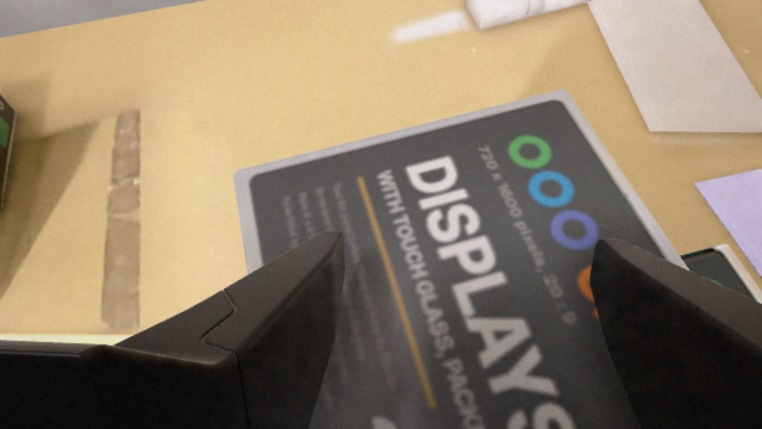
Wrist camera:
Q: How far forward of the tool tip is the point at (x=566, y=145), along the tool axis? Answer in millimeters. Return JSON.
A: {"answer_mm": 45}
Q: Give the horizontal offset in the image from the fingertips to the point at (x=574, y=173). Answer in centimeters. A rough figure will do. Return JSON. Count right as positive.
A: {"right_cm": 3}
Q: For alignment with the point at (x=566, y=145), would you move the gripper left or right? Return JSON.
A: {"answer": "right"}
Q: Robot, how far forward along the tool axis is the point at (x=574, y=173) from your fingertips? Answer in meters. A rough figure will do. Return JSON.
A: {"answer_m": 0.04}
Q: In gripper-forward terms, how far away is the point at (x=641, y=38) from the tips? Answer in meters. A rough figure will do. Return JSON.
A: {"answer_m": 0.39}
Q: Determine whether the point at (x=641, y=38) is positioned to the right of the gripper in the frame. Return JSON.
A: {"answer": true}
